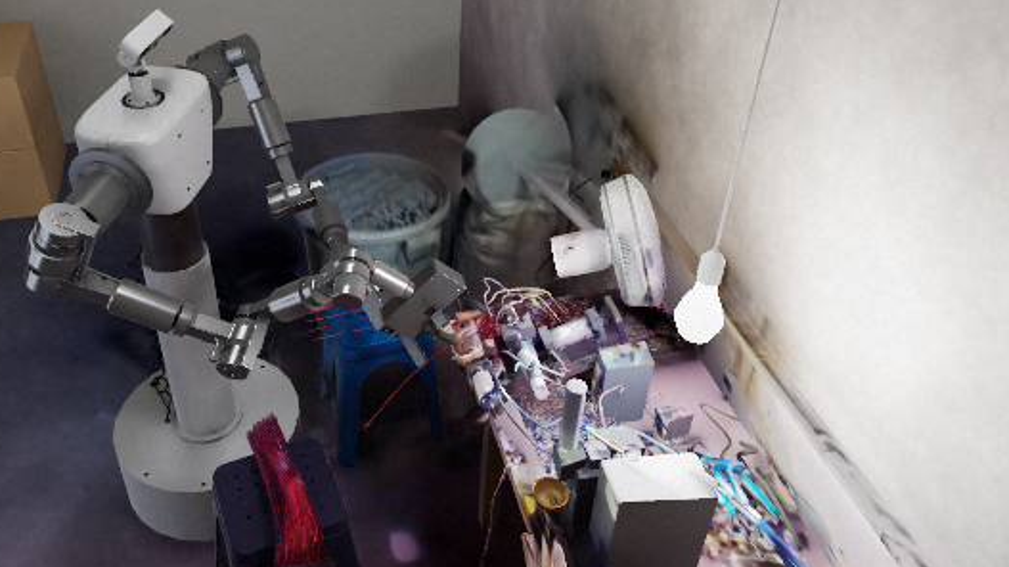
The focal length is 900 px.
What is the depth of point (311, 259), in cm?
302.9
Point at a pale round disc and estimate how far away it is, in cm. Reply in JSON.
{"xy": [512, 146], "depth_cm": 298.9}
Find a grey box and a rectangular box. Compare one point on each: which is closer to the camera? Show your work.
Grey box: pixel (636, 372), depth ≈ 194.2 cm
Rectangular box: pixel (650, 510), depth ≈ 156.2 cm
Compare the depths: 156.2 < 194.2
Closer to the camera: rectangular box
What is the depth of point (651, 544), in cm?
162.5
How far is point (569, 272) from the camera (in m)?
2.22
